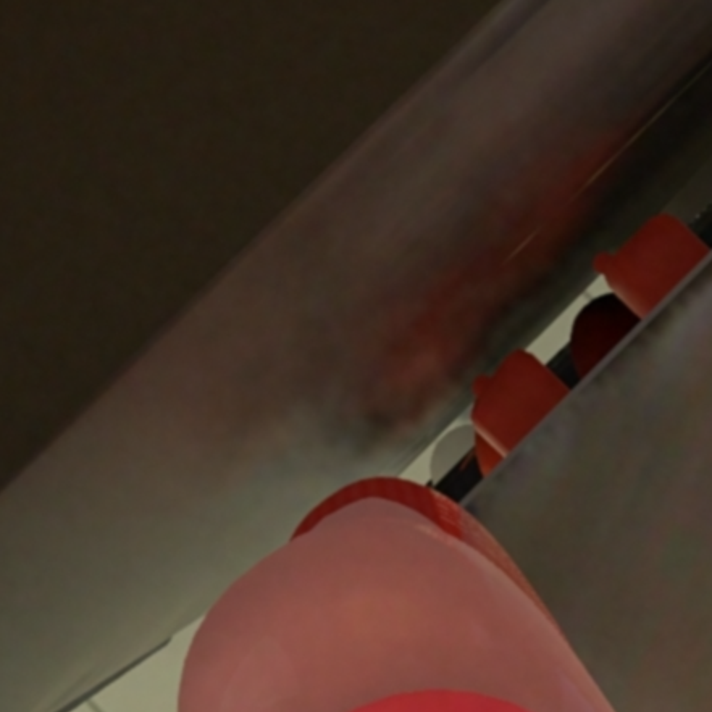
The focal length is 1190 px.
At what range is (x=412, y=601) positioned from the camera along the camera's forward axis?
11.7 centimetres

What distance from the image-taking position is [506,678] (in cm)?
11.3

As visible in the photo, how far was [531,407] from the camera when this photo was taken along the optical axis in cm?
35.6

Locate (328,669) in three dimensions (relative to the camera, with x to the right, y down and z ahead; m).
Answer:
(-0.003, 0.030, 0.114)

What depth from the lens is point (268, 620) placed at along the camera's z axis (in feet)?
0.39

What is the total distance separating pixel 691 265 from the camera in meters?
0.36

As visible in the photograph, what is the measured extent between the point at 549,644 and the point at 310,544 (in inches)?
1.06

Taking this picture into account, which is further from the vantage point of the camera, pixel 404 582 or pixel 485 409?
pixel 485 409

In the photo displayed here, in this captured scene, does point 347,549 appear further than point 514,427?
No

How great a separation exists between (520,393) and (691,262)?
0.215 feet

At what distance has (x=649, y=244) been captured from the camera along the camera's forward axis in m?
0.36

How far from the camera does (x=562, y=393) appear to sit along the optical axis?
14.08 inches

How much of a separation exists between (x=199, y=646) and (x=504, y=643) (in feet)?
0.10

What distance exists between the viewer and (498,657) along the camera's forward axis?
0.11m

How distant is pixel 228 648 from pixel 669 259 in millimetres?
268

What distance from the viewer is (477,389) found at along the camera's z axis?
41.5 cm

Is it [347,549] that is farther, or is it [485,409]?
[485,409]

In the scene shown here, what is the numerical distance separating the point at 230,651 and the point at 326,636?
1.1cm

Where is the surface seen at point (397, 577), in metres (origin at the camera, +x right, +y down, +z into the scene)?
(0.004, 0.022, 0.119)

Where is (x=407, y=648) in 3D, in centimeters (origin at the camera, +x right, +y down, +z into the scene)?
(0.5, 2.8, 11.4)
